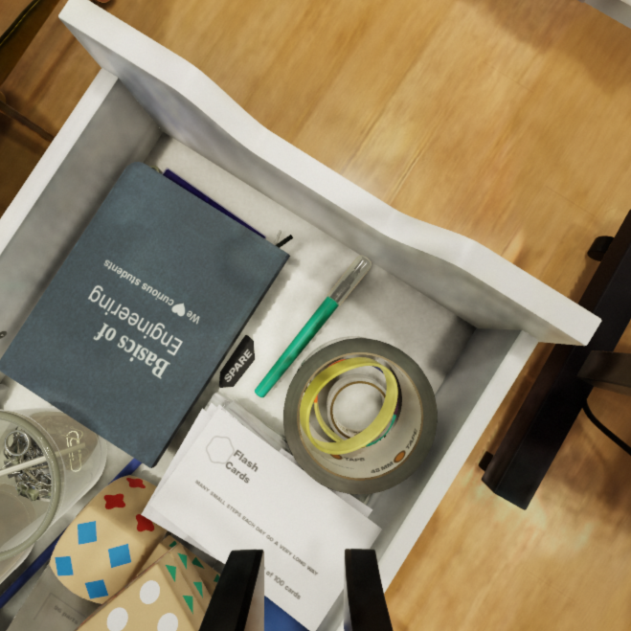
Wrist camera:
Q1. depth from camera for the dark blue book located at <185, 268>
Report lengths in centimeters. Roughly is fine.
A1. 23

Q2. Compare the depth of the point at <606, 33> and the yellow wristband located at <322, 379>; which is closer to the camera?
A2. yellow wristband located at <322, 379>

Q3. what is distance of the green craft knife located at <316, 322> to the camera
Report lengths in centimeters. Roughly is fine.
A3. 25

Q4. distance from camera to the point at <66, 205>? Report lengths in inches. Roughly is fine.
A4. 9

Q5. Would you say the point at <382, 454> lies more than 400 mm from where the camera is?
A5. no

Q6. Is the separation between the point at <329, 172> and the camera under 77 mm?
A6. no

